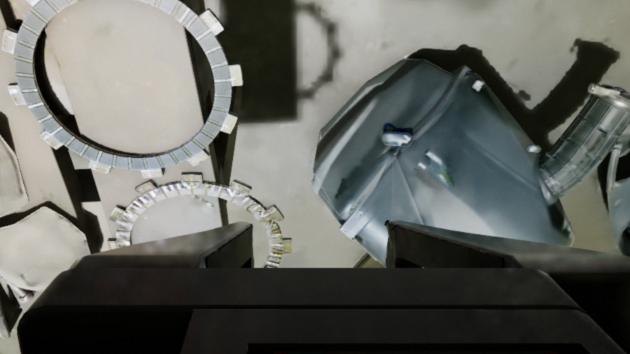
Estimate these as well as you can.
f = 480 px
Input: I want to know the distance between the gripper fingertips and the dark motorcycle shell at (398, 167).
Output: Estimated at 384 millimeters.
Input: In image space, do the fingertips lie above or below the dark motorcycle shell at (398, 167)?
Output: In the photo, the fingertips are below the dark motorcycle shell at (398, 167).
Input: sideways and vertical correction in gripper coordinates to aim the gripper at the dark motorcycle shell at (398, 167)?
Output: Shift 110 millimeters right and 94 millimeters down.
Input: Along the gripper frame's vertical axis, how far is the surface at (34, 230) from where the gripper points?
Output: The up/down offset of the surface at (34, 230) from the tool axis, in the end effector's frame, is 64 millimeters down.
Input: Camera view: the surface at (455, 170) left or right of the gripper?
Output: Right.
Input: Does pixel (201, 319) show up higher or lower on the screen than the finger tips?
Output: Pixel (201, 319) is lower in the photo.
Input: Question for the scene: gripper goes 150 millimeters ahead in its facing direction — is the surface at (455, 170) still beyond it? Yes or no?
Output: Yes
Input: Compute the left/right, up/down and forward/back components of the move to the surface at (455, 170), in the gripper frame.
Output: You'd move 162 millimeters right, 90 millimeters down and 334 millimeters forward.
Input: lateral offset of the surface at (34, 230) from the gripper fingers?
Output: 164 millimeters left, approximately.
